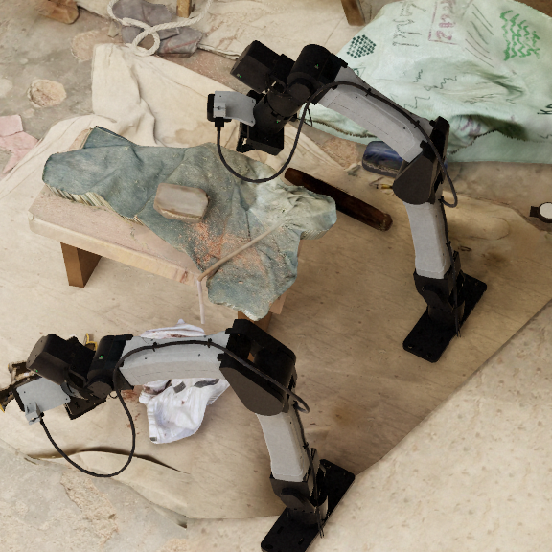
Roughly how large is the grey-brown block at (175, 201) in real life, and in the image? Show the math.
Real size ≈ 8.8 cm
Endpoints: (155, 198), (207, 207)
Apparent size = √((207 - 155)² + (207 - 198)²) = 53 px
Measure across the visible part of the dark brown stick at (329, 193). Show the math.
Real size ≈ 23.3 cm
Endpoints: (286, 170), (390, 227)
Apparent size = √((390 - 286)² + (227 - 170)²) = 119 px
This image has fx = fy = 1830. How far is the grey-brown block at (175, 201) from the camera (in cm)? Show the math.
Distance = focal length × real size / apparent size = 1830 × 8.8 / 53 = 303.8 cm
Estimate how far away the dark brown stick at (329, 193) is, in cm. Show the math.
Distance = focal length × real size / apparent size = 1830 × 23.3 / 119 = 358.3 cm
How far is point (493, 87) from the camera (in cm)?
348.1
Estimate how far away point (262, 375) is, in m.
2.634
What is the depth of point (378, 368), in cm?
320.4
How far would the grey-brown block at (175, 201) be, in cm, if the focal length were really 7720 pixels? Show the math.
Distance = focal length × real size / apparent size = 7720 × 8.8 / 53 = 1281.8 cm
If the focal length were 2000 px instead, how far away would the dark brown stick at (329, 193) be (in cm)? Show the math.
Distance = focal length × real size / apparent size = 2000 × 23.3 / 119 = 391.6 cm
